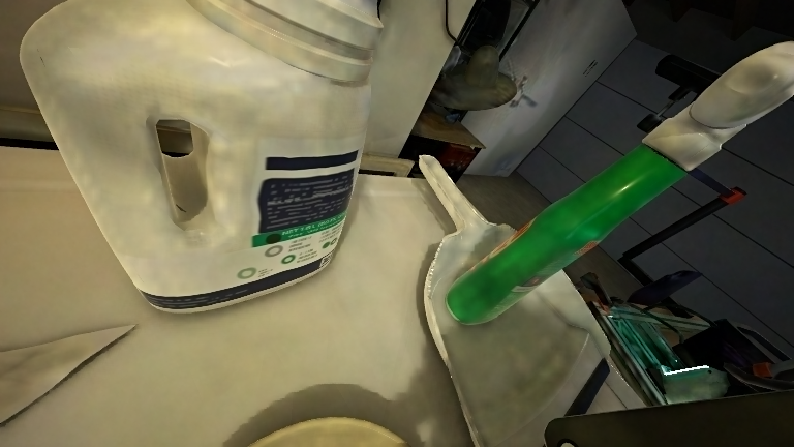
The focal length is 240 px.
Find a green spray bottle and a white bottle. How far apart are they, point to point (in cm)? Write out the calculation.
Green spray bottle: pixel (501, 273), depth: about 21.1 cm
White bottle: pixel (278, 222), depth: about 13.8 cm
Difference across the image: about 16.5 cm
Depth difference = 21.1 - 13.8 = 7.3 cm
Total distance = sqrt(difference across the image^2 + depth difference^2) = sqrt(16.5^2 + 7.3^2) = 18.0 cm
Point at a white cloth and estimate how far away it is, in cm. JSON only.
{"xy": [30, 371], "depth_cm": 11.7}
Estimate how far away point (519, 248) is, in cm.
19.7
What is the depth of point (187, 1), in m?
0.081
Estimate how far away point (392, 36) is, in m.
0.346
